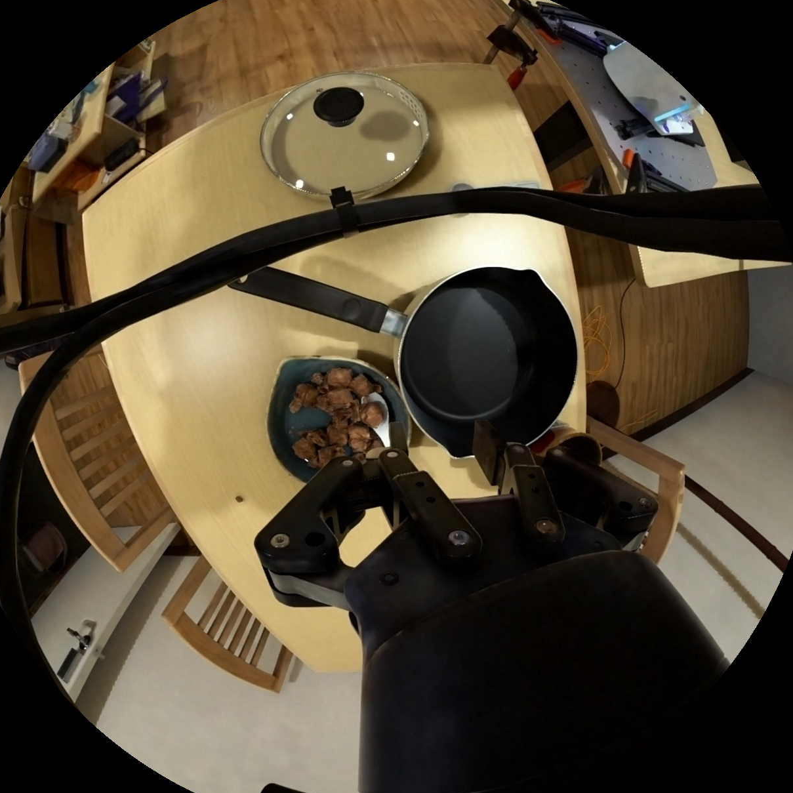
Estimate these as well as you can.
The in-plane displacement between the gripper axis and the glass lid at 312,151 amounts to 11.0 cm to the left and 26.0 cm up.
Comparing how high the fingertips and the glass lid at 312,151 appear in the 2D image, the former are lower.
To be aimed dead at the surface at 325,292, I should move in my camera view up.
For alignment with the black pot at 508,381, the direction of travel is right.
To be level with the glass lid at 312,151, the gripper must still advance 16.4 cm.
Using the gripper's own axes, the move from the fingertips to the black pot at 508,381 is 13.9 cm to the right, 2.1 cm down and 21.4 cm forward.
